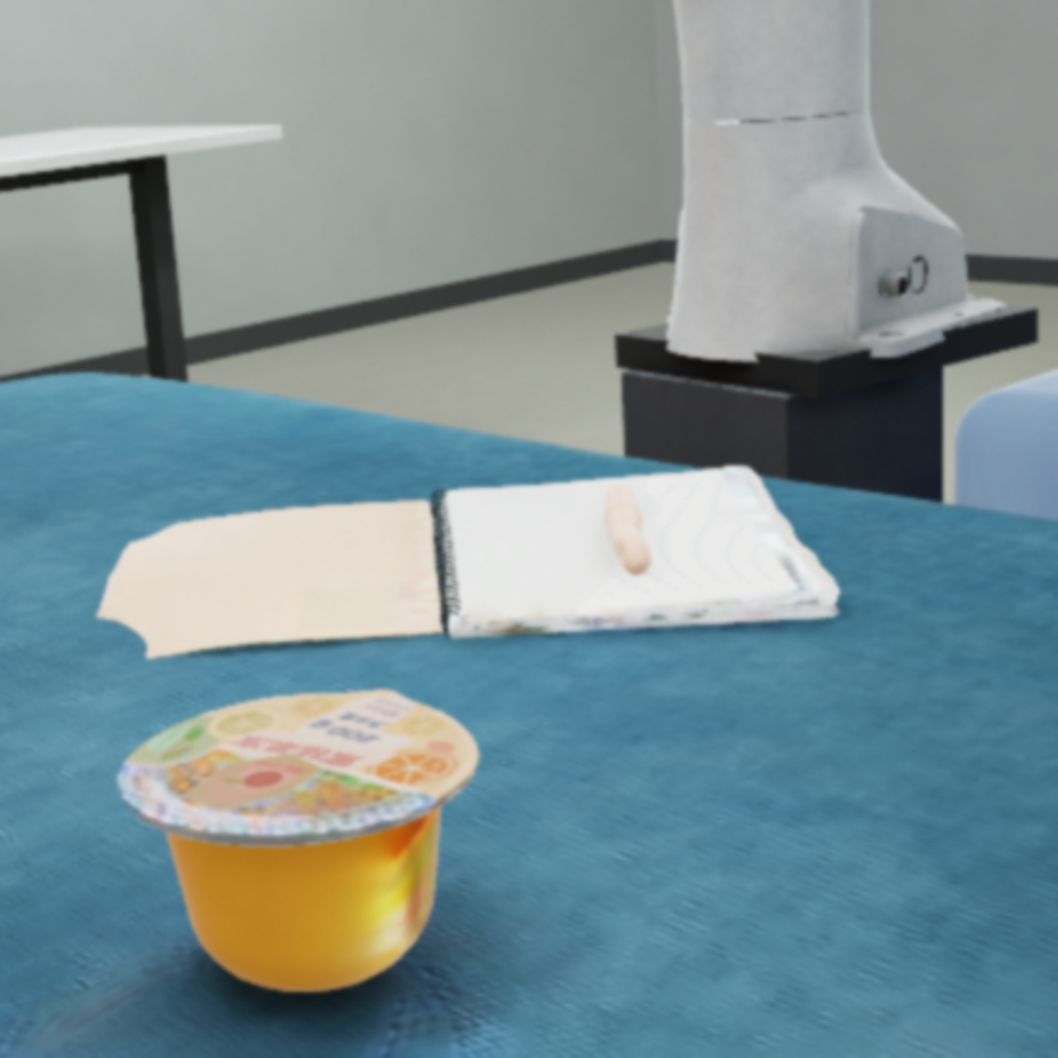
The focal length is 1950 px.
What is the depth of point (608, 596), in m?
0.770
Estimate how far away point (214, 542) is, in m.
0.910
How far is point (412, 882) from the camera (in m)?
0.482
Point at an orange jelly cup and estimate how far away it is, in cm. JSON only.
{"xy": [290, 799], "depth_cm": 47.2}
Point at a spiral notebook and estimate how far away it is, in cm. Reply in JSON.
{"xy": [544, 559], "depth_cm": 82.5}
